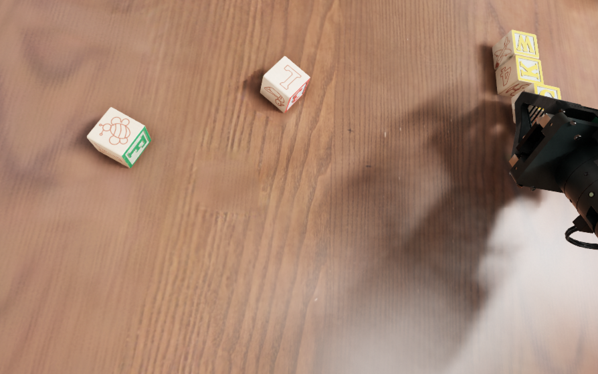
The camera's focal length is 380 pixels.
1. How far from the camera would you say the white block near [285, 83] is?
12.6 inches
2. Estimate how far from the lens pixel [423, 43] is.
15.7 inches
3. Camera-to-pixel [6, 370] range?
10.0 inches
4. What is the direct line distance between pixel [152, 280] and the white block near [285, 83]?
7.5 inches
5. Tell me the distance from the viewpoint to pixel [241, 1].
14.5 inches
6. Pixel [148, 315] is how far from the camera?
11.0 inches
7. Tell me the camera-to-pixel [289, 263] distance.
12.2 inches
